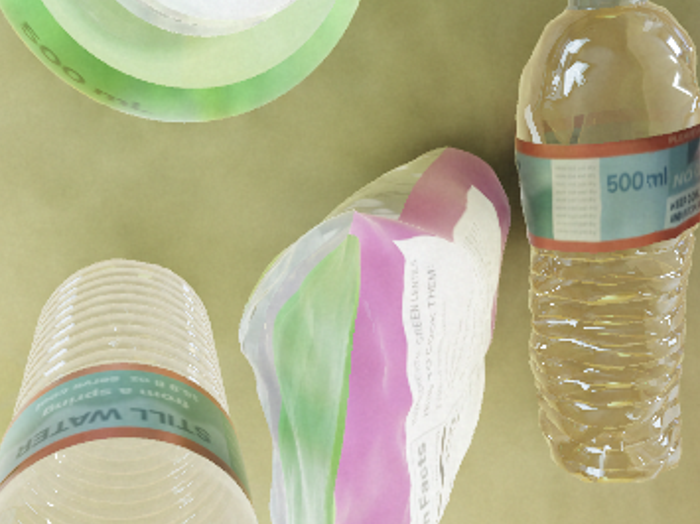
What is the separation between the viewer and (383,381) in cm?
17.1

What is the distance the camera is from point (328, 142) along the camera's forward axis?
310mm

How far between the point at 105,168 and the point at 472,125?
5.15 inches

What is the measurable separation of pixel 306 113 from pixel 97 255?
8.8cm

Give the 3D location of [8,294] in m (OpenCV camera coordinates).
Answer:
(-0.119, 0.011, 0.299)

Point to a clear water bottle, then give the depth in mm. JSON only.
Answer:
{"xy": [586, 99], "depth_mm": 281}

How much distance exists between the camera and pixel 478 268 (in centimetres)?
22.4

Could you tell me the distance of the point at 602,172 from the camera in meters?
0.285

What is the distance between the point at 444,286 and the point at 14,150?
0.167m

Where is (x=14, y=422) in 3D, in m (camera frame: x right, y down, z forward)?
(-0.081, 0.039, 0.207)

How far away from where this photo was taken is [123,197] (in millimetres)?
299

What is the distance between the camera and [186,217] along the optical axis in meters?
0.306

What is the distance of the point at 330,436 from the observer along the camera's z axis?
0.116 m

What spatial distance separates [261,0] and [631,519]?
1.193ft

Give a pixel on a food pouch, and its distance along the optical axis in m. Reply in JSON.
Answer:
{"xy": [338, 300], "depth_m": 0.124}

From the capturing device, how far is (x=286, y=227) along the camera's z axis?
12.43 inches
